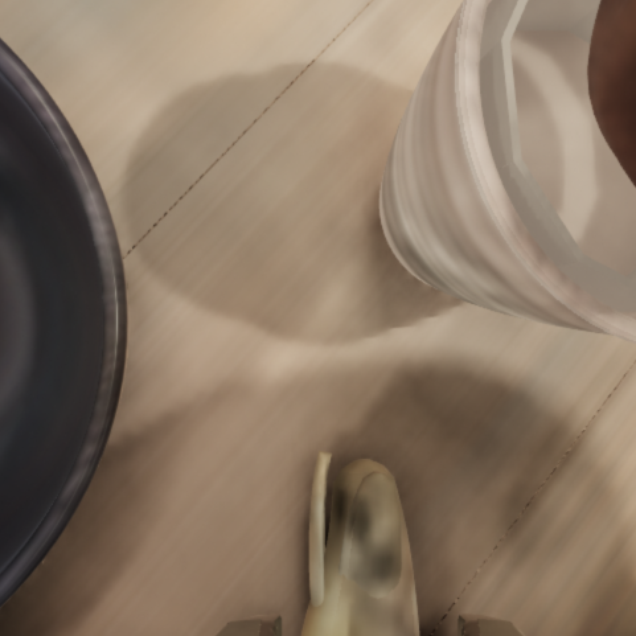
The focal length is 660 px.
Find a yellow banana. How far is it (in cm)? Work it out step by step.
Location: (380, 618)
Edge pixels: (311, 592), (414, 592)
Apparent size = 414 - 311 = 103 px
Actual size ≈ 3.0 cm
Distance from the camera = focal length × actual size / apparent size = 660 × 3.0 / 103 = 19.2 cm
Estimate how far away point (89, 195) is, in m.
0.120
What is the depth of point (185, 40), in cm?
19.7
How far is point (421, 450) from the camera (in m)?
0.212
